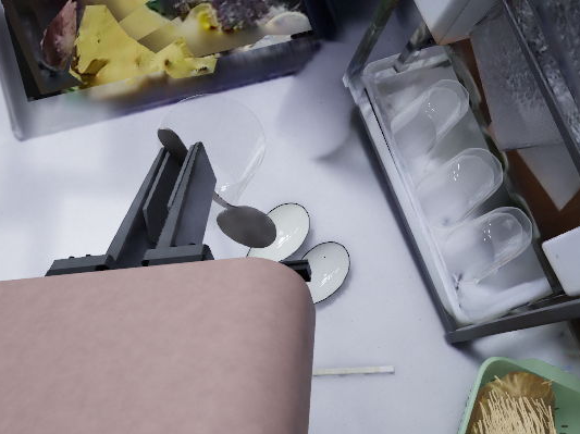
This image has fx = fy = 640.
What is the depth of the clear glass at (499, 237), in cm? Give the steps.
Actual size ~ 8.6 cm
Edges: (445, 265), (530, 222)
Apparent size = sqrt((530 - 445)**2 + (265 - 222)**2) = 95 px
Depth = focal length * actual size / apparent size = 640 * 8.6 / 95 = 57.9 cm
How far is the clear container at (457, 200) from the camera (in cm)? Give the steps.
Actual size ~ 8.2 cm
Edges: (424, 212), (499, 161)
Apparent size = sqrt((499 - 424)**2 + (212 - 161)**2) = 91 px
Depth = focal length * actual size / apparent size = 640 * 8.2 / 91 = 57.7 cm
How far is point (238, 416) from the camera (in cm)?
18.2
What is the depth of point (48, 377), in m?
0.209
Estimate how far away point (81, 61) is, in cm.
63.2
